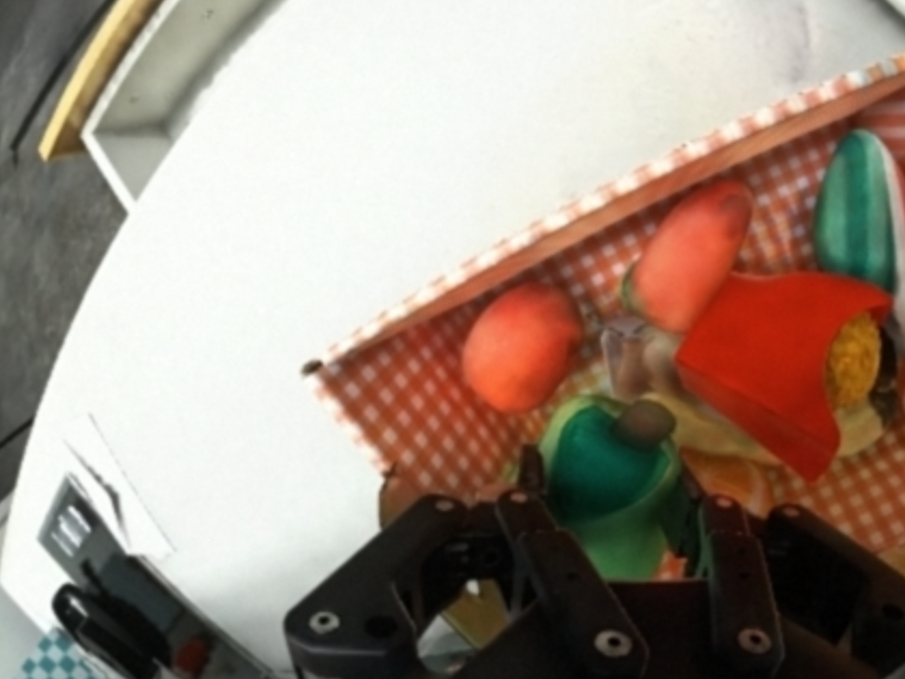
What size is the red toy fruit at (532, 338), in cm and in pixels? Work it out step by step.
True size: about 5.5 cm
Edge pixels: (477, 394), (573, 298)
Size in the image = sqrt((573 - 477)^2 + (394 - 298)^2) = 136 px
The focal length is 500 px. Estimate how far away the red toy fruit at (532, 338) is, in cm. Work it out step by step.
Depth = focal length * true size / size in the image = 500 * 5.5 / 136 = 20.2 cm
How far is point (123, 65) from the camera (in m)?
0.25
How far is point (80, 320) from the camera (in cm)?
28.9
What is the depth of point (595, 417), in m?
0.15
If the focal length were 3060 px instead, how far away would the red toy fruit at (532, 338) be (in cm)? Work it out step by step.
Depth = focal length * true size / size in the image = 3060 * 5.5 / 136 = 123.8 cm
